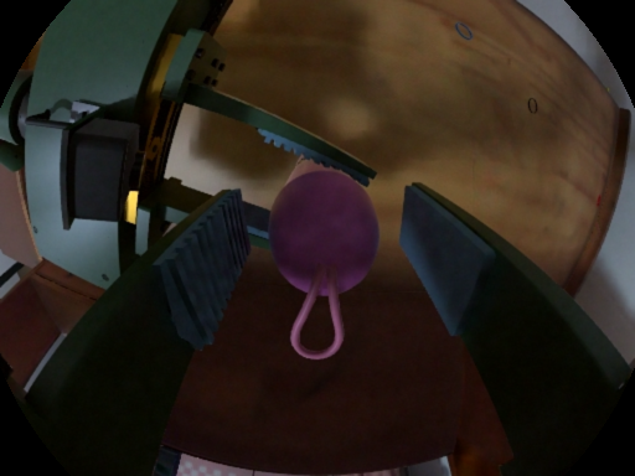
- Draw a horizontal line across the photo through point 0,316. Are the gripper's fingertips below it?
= no
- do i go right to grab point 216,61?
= no
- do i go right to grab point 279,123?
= no
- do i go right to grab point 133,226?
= no
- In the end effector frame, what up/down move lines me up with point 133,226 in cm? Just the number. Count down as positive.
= 0.5
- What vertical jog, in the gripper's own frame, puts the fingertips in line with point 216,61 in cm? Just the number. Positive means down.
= -6.1
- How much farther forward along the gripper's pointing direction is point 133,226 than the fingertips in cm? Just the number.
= 0.7
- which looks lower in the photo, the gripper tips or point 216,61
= the gripper tips
